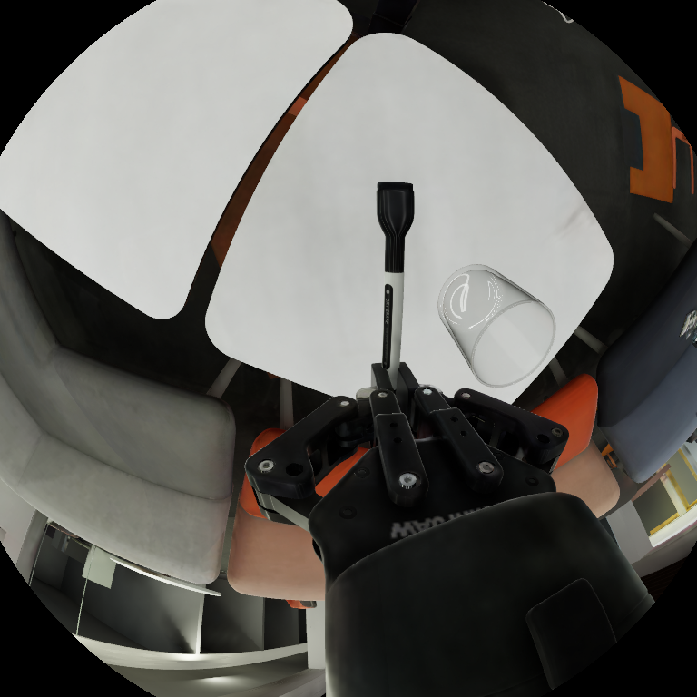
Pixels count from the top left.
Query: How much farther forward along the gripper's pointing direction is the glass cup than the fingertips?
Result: 81 mm
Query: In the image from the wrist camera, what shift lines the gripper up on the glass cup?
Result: right 139 mm and up 20 mm
